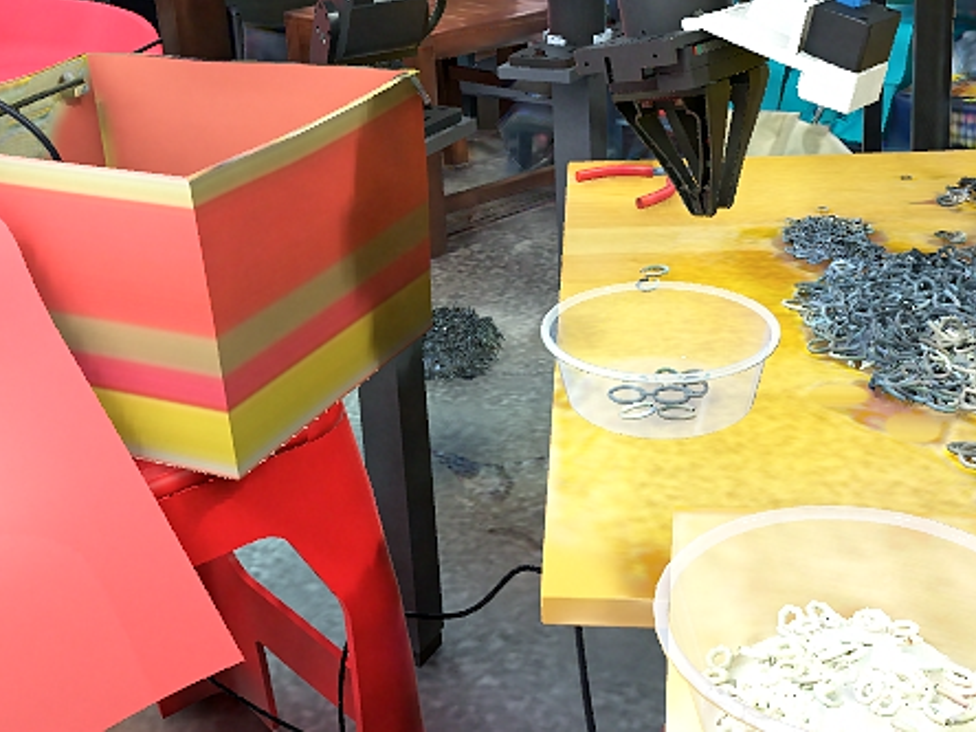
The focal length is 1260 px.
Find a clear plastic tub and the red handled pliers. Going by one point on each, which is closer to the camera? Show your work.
Clear plastic tub: pixel (612, 335), depth ≈ 68.6 cm
Red handled pliers: pixel (653, 198), depth ≈ 92.6 cm
Compare the depths: 68.6 < 92.6
Closer to the camera: clear plastic tub
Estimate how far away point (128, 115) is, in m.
0.930
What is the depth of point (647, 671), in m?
1.183
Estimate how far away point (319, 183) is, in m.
0.711
